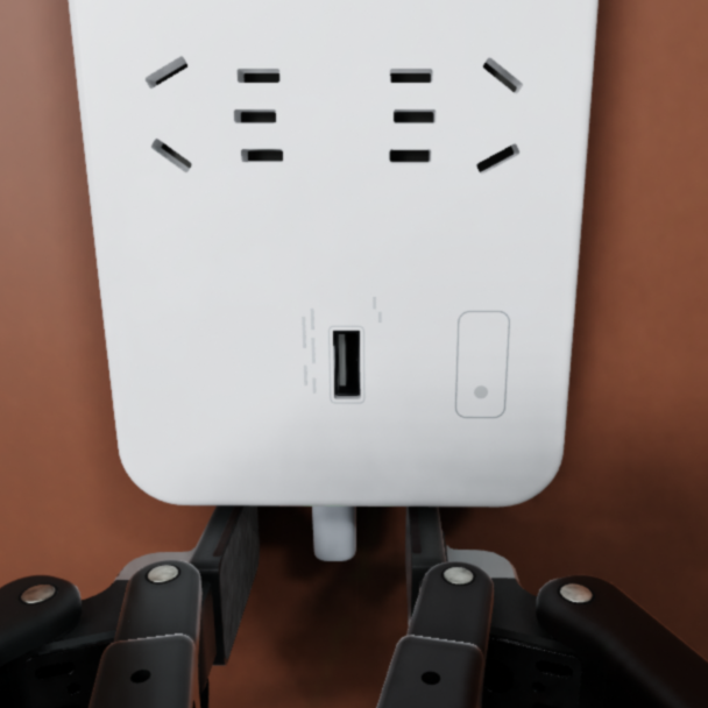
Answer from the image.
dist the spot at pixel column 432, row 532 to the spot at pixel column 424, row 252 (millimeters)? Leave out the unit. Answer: 53
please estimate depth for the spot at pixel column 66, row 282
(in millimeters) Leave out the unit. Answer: 159
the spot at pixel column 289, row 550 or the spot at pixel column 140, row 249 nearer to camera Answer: spot at pixel column 140, row 249
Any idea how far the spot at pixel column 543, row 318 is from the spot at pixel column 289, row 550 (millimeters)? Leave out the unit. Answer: 87
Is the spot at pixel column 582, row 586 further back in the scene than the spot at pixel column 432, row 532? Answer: no
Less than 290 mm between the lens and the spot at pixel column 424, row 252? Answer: yes
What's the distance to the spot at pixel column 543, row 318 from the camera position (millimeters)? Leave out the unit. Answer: 129
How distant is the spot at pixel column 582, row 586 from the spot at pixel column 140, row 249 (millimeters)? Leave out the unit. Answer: 95
